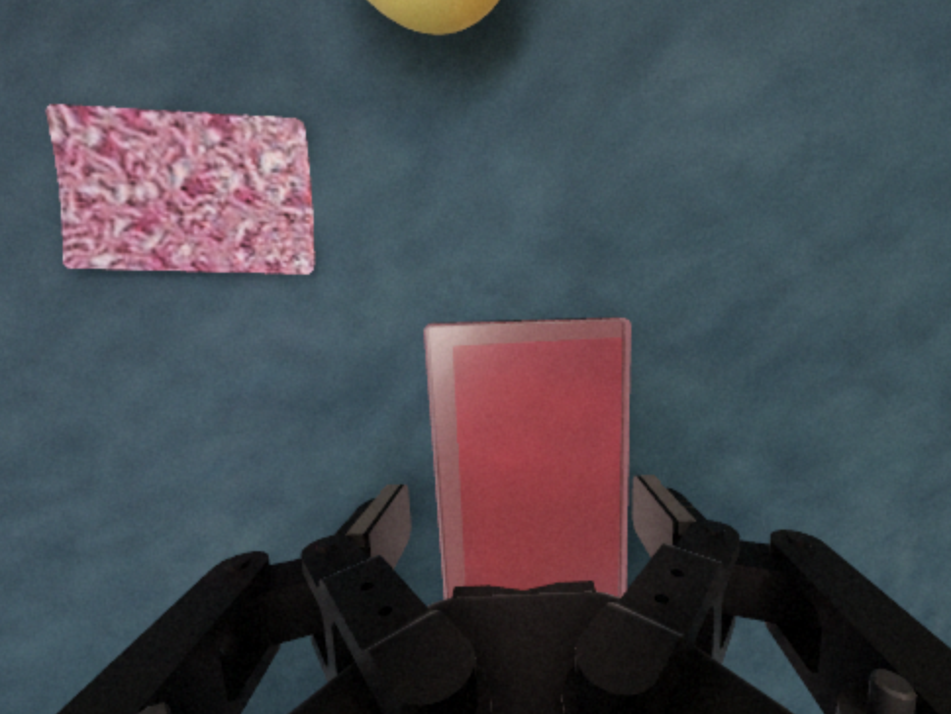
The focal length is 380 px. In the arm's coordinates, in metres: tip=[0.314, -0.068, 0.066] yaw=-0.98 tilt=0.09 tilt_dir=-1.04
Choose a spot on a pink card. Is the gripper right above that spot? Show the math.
Pink card: pixel (195, 212)
Where the gripper would land: (518, 484)
Error right in the image ≈ -0.116 m
Error up in the image ≈ 0.112 m
Image right, in the arm's axes = (cos(yaw), sin(yaw)) = (cos(-0.98), sin(-0.98)) = (0.557, -0.830)
Image up, in the arm's axes = (-sin(yaw), cos(yaw)) = (0.830, 0.557)
Move = error right × image right + error up × image up = -0.116 × (0.557, -0.830) + 0.112 × (0.830, 0.557) = (0.028, 0.159) m
New position = tip + move = (0.314, -0.068) + (0.028, 0.159) = (0.342, 0.091) m
Distance to move = √(0.028² + 0.159²) = 0.161 m
Lined up (within 0.02 m)? 0.161 ≥ 0.02, so no
